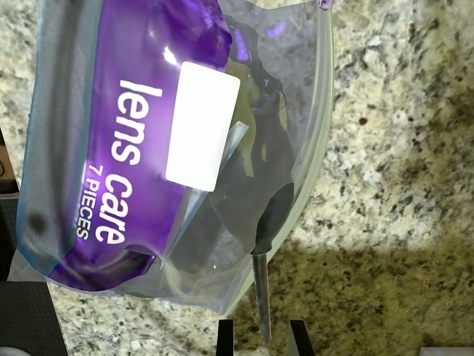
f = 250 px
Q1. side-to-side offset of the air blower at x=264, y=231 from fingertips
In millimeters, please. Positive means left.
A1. -3

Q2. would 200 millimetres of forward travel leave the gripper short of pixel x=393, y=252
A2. No

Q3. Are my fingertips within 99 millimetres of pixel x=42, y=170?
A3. No

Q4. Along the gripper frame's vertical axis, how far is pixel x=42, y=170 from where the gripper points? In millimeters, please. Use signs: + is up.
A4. 83

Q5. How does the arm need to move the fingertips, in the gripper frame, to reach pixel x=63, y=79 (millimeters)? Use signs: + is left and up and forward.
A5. [95, 128, 9]

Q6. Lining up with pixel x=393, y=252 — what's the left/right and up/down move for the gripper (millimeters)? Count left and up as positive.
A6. [-111, 13]

